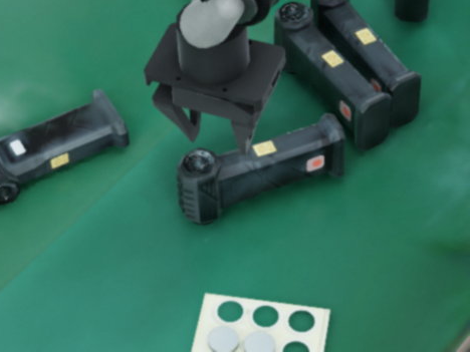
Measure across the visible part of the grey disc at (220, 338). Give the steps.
True size ≈ 2.6 cm
Edges: (208, 338), (238, 338)
Apparent size = 238 − 208 = 30 px
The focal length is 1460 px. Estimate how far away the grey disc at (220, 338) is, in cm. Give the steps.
Depth = focal length × true size ÷ apparent size = 1460 × 2.6 ÷ 30 = 126.5 cm
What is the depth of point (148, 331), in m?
1.259
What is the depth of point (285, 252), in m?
1.302
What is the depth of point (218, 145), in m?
1.398
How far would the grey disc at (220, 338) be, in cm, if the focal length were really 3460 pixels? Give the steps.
Depth = focal length × true size ÷ apparent size = 3460 × 2.6 ÷ 30 = 299.9 cm
